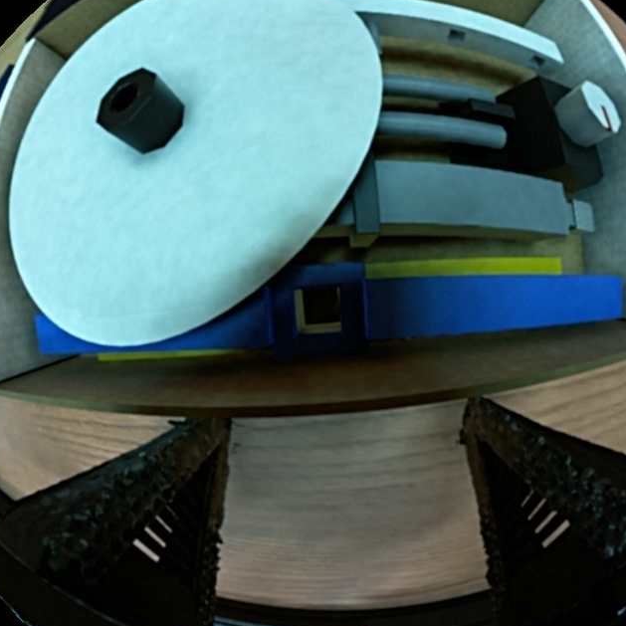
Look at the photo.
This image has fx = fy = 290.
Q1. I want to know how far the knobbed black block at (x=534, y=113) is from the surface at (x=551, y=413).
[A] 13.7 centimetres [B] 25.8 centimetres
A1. [A]

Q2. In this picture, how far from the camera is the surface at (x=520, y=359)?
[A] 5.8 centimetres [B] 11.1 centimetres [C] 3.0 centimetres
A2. [A]

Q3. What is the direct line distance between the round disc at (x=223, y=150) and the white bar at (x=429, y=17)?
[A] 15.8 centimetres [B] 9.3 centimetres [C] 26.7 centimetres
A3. [B]

